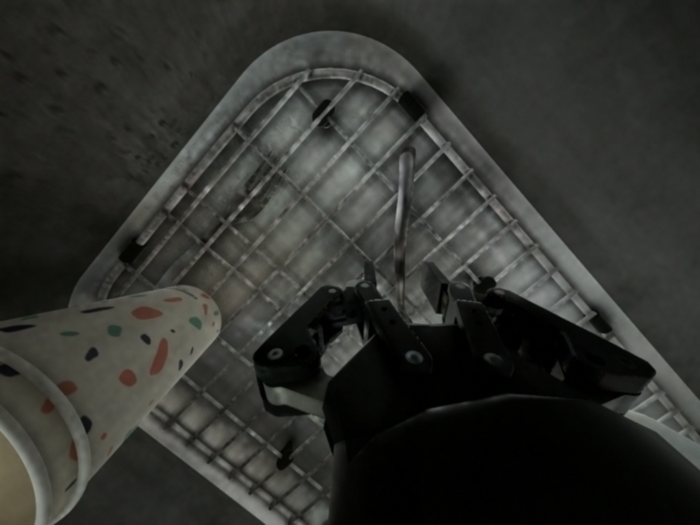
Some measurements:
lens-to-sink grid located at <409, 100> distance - 0.158 m.
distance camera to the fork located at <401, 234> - 0.159 m.
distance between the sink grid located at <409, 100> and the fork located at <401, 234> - 0.096 m.
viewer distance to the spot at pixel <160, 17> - 0.107 m.
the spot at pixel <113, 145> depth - 0.133 m.
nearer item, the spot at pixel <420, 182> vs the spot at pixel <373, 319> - The spot at pixel <373, 319>.
